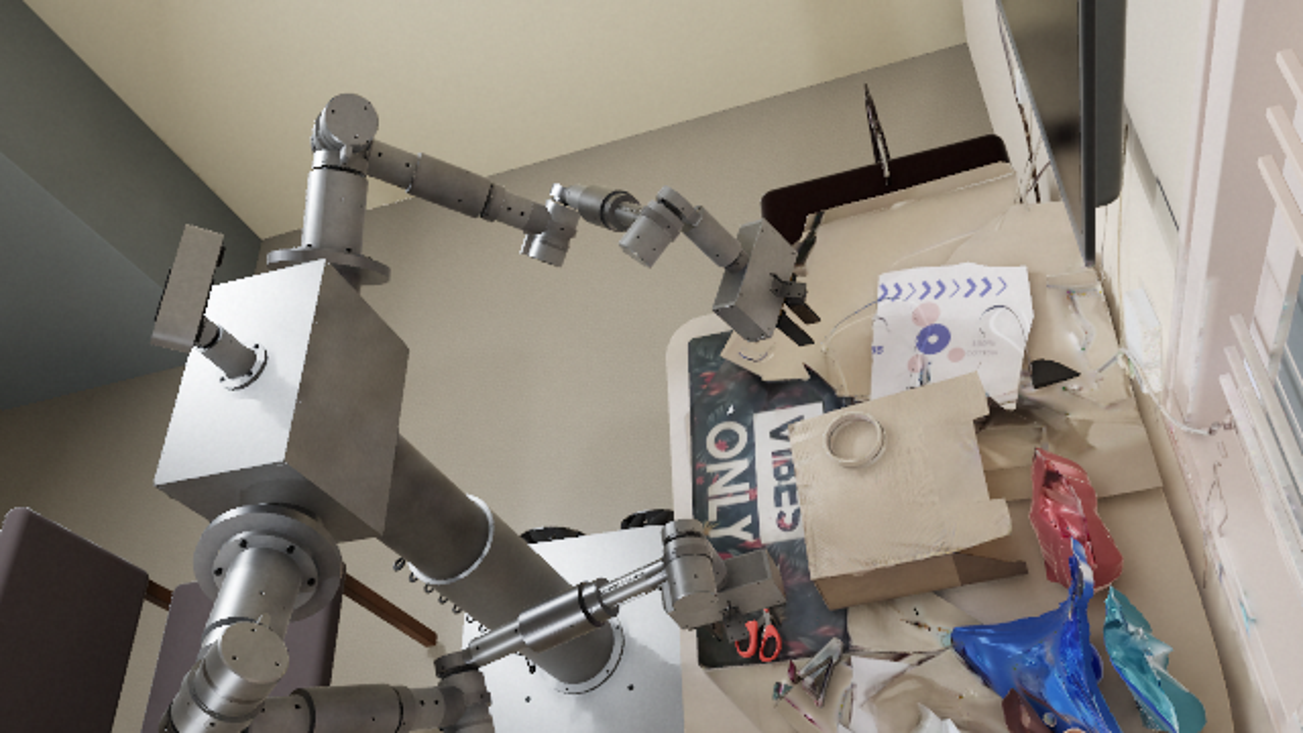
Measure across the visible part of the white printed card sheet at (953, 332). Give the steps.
Real size: about 25.8 cm
Edge pixels: (871, 326), (1028, 338)
Size in the image = sqrt((1028 - 871)^2 + (338 - 326)^2) = 157 px
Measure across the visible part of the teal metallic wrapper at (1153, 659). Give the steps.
Real size: about 6.9 cm
Edge pixels: (1121, 677), (1172, 649)
Size in the image = sqrt((1172 - 1121)^2 + (677 - 649)^2) = 58 px
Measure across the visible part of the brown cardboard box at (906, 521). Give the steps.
Real size: about 28.2 cm
Edge pixels: (877, 399), (923, 592)
Size in the image = sqrt((923 - 877)^2 + (592 - 399)^2) = 198 px
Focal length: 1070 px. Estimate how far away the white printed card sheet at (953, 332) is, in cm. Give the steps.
Distance from the camera = focal length * real size / size in the image = 1070 * 25.8 / 157 = 175.8 cm
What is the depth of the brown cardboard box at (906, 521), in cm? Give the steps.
Distance from the camera = focal length * real size / size in the image = 1070 * 28.2 / 198 = 152.4 cm
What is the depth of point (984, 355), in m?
1.648
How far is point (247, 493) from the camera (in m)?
1.271
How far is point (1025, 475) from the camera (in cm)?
157.1
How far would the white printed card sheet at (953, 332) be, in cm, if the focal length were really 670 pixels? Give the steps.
Distance from the camera = focal length * real size / size in the image = 670 * 25.8 / 157 = 110.1 cm
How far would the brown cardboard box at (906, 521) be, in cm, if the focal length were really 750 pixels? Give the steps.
Distance from the camera = focal length * real size / size in the image = 750 * 28.2 / 198 = 106.8 cm
